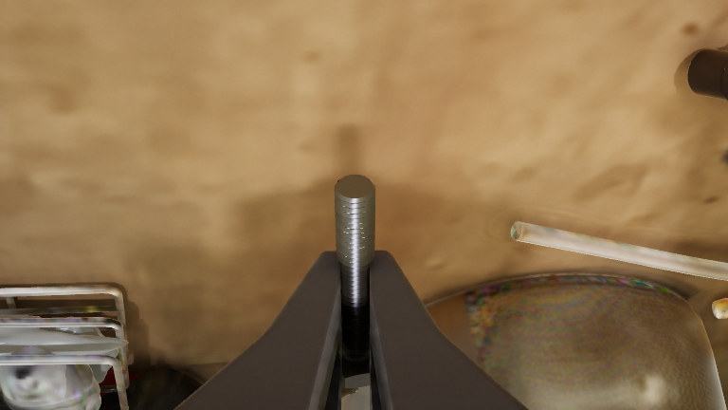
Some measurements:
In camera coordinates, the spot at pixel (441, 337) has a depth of 0.103 metres.
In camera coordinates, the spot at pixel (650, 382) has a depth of 0.253 metres.
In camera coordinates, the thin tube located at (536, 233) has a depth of 0.235 metres.
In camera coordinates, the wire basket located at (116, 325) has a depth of 0.229 metres.
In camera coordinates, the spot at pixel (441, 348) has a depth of 0.100 metres.
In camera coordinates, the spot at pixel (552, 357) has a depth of 0.250 metres.
